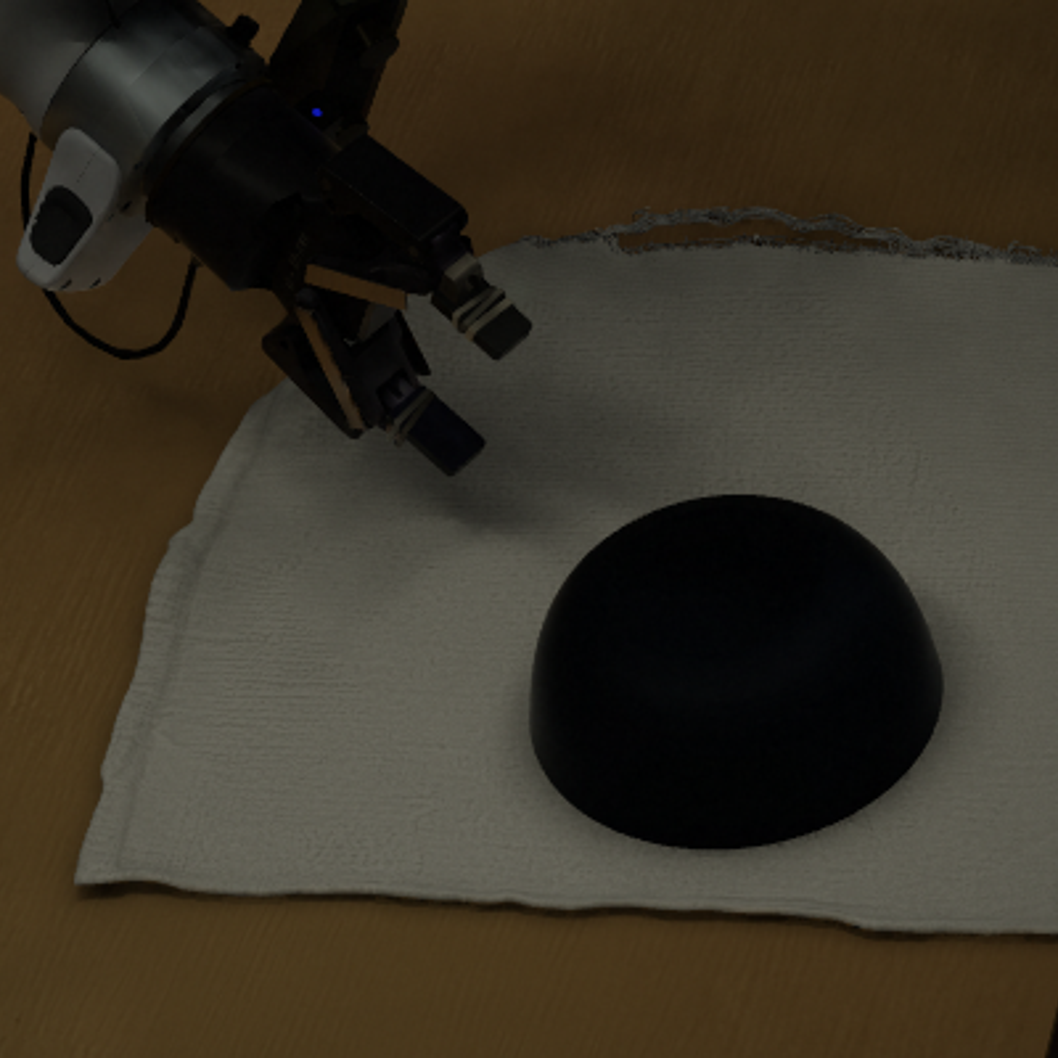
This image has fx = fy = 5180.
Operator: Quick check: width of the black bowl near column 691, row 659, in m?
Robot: 0.17 m
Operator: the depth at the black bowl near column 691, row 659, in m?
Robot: 2.06 m
